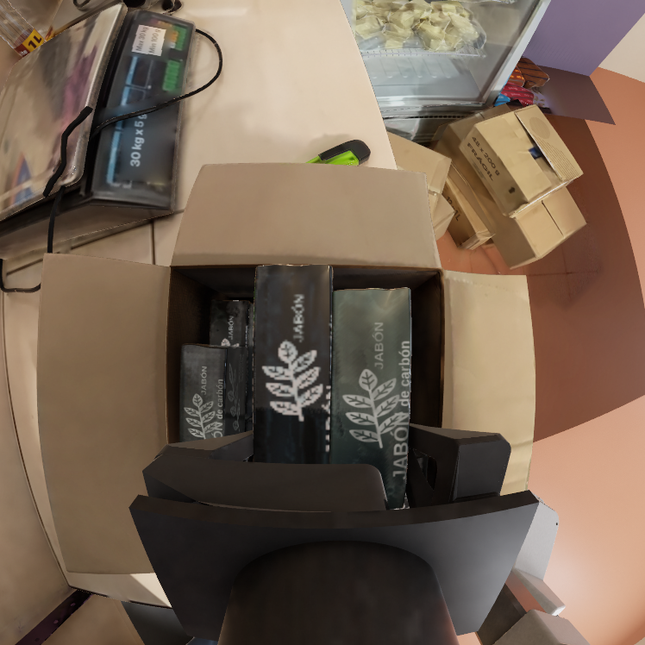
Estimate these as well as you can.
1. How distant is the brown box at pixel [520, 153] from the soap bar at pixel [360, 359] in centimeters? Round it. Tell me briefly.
About 104 cm apart.
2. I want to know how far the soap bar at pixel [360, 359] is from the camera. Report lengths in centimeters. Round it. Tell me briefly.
Looks like 14 cm.
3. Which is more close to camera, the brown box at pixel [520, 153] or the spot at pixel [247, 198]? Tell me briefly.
It's the spot at pixel [247, 198].
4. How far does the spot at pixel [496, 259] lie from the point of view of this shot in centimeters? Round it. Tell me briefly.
Approximately 121 cm.
